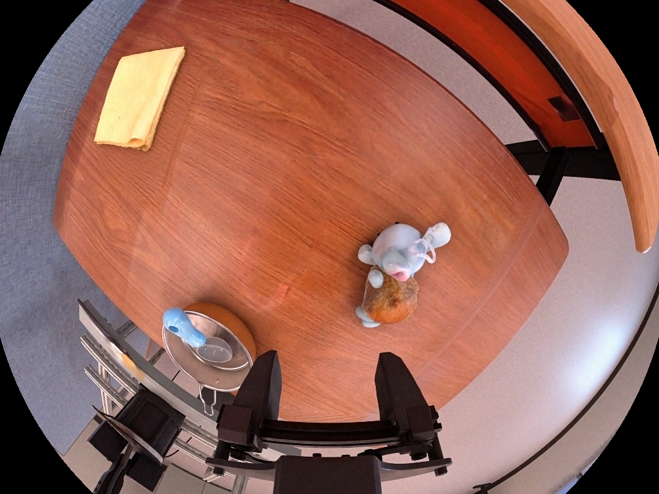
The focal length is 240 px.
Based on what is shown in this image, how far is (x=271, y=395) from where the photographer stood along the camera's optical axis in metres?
0.093

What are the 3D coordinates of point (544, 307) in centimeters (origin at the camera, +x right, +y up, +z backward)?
(121.8, -34.5, -91.0)

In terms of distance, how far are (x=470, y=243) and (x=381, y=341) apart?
122 millimetres

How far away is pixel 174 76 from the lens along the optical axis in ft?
0.465

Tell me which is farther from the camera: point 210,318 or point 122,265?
point 122,265

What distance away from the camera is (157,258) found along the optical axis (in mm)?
188

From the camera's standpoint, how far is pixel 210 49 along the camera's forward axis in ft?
0.456

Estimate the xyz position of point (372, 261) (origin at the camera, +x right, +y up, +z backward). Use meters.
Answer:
(0.032, -0.011, -0.171)

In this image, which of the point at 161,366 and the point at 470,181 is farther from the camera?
the point at 161,366

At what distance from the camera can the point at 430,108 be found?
154 mm

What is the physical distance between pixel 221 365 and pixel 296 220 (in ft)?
0.592

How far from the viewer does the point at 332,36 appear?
139 millimetres

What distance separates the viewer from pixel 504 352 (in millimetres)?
978

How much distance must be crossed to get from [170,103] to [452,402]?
5.487 ft

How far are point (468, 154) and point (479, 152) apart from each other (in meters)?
0.012

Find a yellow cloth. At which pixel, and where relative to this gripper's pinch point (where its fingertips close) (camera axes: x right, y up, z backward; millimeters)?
[141, 105], offset (-179, 200, -26)

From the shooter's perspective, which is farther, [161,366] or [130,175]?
[161,366]

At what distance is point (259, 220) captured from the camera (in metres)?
0.179
